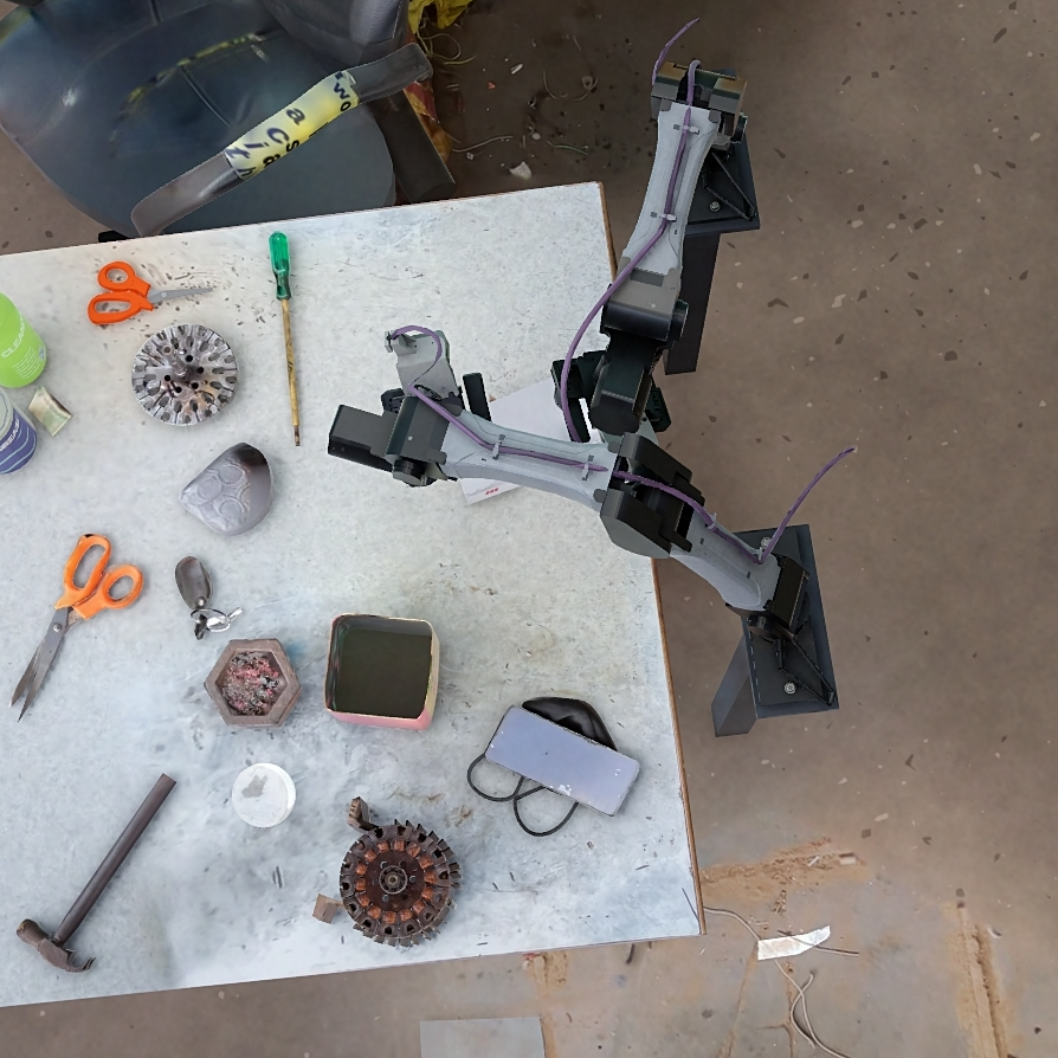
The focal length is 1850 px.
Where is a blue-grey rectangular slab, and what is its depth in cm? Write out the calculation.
Location: (604, 778)
Opposite edges: (496, 729), (628, 791)
Apparent size = √((628 − 496)² + (791 − 729)²) = 146 px
True size ≈ 16.9 cm
Depth = focal length × true size ÷ apparent size = 1850 × 16.9 ÷ 146 = 214.1 cm
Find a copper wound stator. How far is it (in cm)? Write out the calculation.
Location: (394, 882)
Opposite edges: (395, 825), (395, 938)
Apparent size = 938 − 825 = 113 px
True size ≈ 12.2 cm
Depth = focal length × true size ÷ apparent size = 1850 × 12.2 ÷ 113 = 199.7 cm
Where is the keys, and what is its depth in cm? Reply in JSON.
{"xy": [188, 574], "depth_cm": 225.8}
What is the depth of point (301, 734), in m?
2.205
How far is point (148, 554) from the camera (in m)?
2.281
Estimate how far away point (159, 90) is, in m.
2.777
